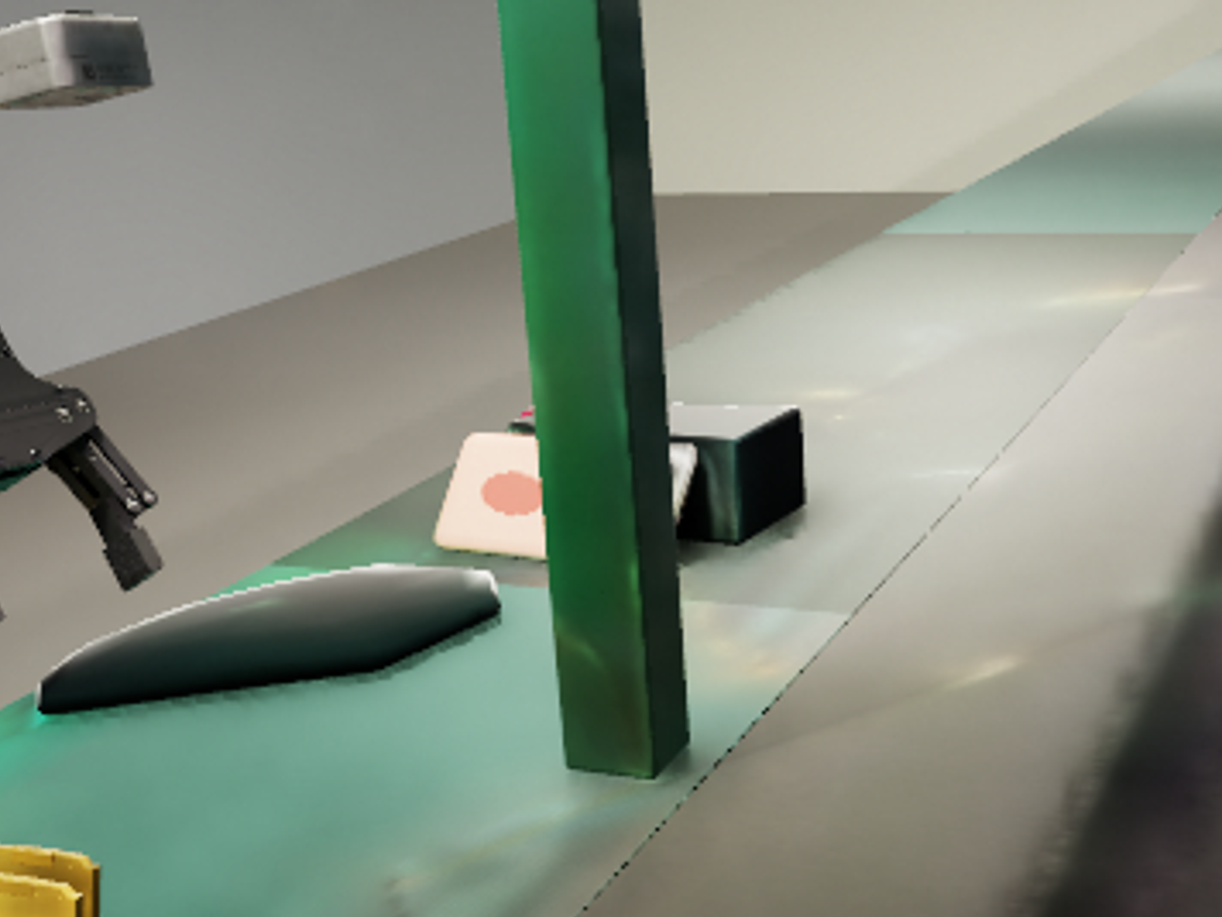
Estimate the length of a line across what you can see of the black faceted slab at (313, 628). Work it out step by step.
Physical span ≈ 25.2 cm
Opposite edges: (45, 673), (497, 598)
Apparent span = √((497 - 45)² + (673 - 598)²) = 458 px
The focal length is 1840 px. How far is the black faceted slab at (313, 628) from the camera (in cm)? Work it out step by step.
Depth = focal length × physical span / apparent span = 1840 × 25.2 / 458 = 101.2 cm
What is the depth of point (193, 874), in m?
0.801
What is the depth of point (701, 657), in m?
1.006
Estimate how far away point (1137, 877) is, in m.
0.747
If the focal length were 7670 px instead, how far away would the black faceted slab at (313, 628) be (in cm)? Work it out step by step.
Depth = focal length × physical span / apparent span = 7670 × 25.2 / 458 = 422.0 cm
